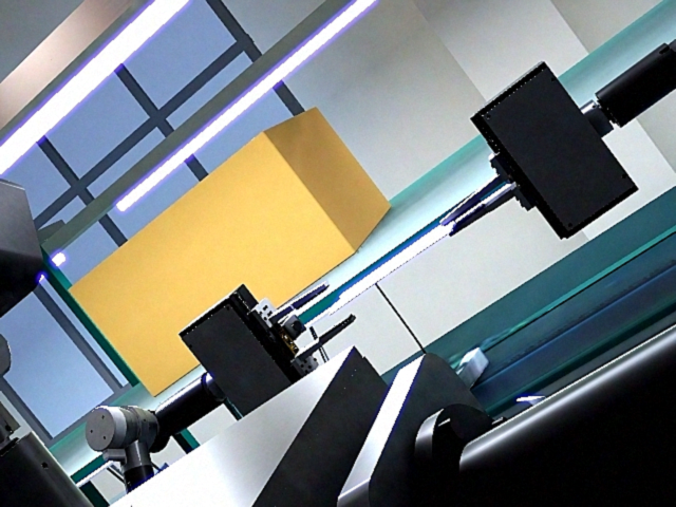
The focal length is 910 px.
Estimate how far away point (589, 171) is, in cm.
87.5
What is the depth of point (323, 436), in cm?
39.9
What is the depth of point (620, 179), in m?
0.872
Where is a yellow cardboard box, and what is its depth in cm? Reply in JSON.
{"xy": [294, 203], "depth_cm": 155.3}
